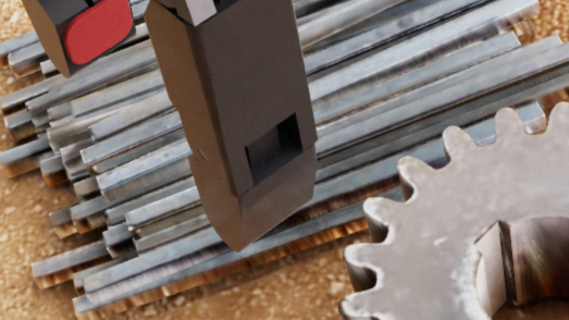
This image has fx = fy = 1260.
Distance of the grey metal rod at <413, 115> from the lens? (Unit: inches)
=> I'd say 25.5 inches.
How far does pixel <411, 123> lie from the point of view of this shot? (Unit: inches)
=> Roughly 25.5 inches.
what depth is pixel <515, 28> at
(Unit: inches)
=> Estimated at 26.9 inches.
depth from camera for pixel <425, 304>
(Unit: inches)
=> The depth is 21.2 inches.
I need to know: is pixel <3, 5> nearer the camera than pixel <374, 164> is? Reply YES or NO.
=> NO.
